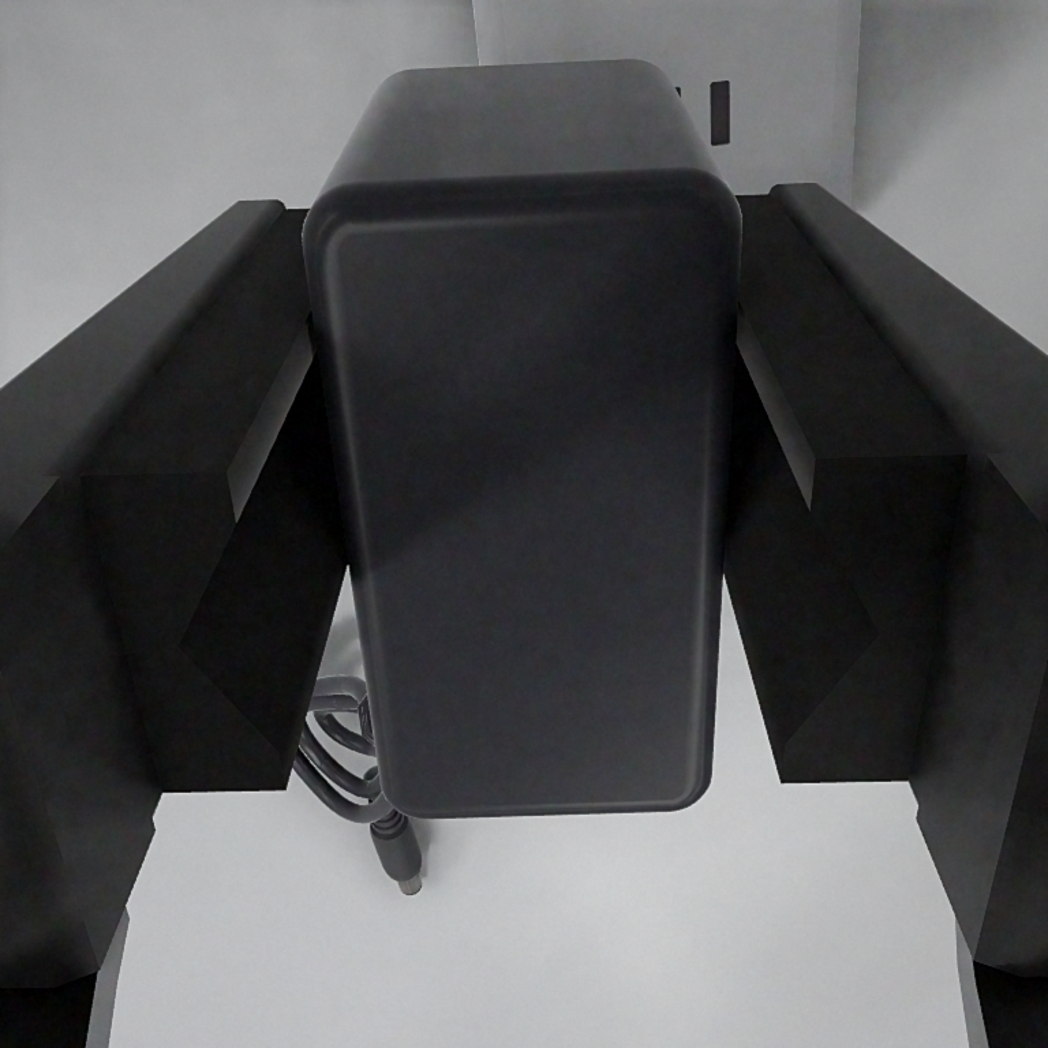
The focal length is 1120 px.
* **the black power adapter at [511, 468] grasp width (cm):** 3
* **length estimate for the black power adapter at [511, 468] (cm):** 7
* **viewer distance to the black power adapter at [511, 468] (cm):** 8
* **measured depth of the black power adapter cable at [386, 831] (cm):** 24
